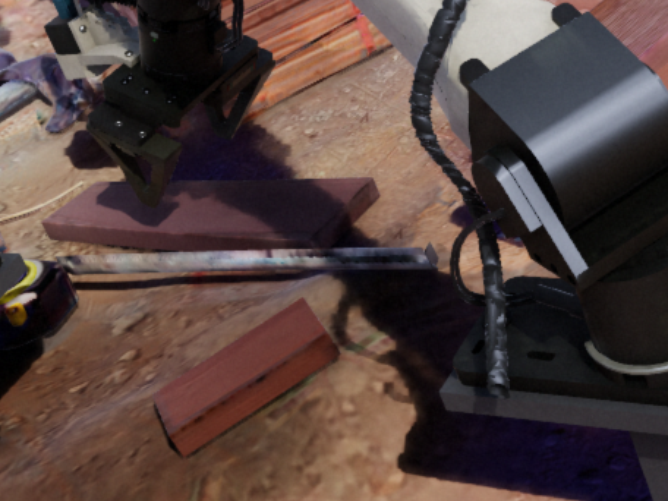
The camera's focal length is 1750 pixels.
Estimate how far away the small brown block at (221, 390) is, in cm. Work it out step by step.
Physical size ≈ 11.3 cm
Opposite edges: (165, 427), (323, 325)
Size in pixels = √((323 − 165)² + (427 − 325)²) = 188 px
Distance = focal length × physical size ÷ size in pixels = 1750 × 11.3 ÷ 188 = 105.2 cm
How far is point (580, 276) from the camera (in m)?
0.74
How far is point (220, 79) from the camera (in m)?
1.22
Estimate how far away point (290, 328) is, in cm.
109.4
